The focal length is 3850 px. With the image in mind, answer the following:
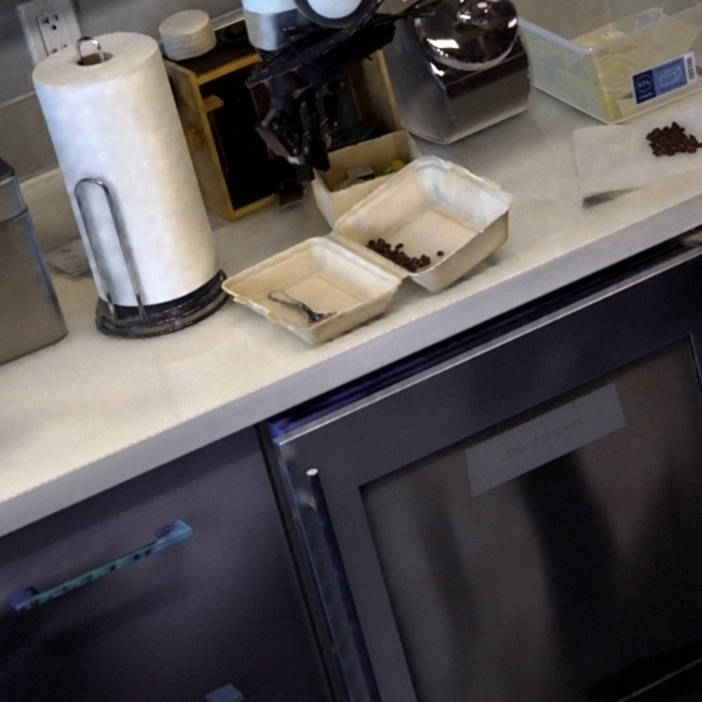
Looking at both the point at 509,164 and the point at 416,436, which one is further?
the point at 509,164

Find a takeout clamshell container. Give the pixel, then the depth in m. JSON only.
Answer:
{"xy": [444, 220], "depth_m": 4.521}

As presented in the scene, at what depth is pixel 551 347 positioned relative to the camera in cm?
438.9

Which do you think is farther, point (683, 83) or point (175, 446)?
point (683, 83)

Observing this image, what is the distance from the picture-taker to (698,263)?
175.14 inches

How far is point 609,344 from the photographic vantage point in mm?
4424

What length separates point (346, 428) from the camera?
429.6 cm

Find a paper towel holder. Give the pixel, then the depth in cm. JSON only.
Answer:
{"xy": [149, 312], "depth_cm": 448.2}

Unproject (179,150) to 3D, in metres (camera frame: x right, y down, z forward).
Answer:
(-0.197, -0.231, 4.439)

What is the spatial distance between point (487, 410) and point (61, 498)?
50.8cm

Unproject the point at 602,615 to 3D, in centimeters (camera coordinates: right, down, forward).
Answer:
(29.6, 31.1, 453.6)

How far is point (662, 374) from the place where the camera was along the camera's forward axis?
4.479m

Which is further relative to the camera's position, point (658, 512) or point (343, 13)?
point (658, 512)

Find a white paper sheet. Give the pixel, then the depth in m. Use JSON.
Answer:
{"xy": [594, 145], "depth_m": 4.654}

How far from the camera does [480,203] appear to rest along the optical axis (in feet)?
14.667

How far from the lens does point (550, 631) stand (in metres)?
4.508

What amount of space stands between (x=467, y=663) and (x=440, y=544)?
15.8cm

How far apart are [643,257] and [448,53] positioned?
41.1cm

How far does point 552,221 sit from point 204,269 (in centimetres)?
41.0

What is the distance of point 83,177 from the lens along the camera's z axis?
4420 millimetres
